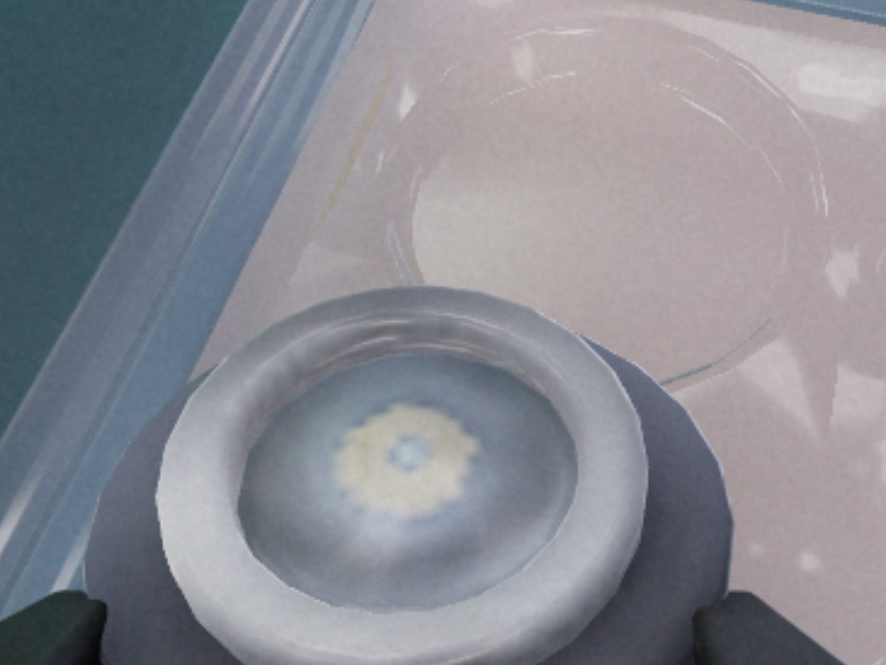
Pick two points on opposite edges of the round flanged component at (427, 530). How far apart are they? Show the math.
True span ≈ 3.9 cm
Endpoints: (89, 530), (734, 530)
Apparent span = 734 − 89 = 645 px
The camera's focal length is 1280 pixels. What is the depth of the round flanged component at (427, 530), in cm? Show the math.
Distance from the camera = focal length × true span ÷ apparent span = 1280 × 3.9 ÷ 645 = 7.7 cm
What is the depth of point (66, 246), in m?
0.154
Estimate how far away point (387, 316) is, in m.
0.087
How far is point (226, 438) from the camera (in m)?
0.080
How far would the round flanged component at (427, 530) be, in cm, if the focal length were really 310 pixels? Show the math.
Distance from the camera = focal length × true span ÷ apparent span = 310 × 3.9 ÷ 645 = 1.9 cm
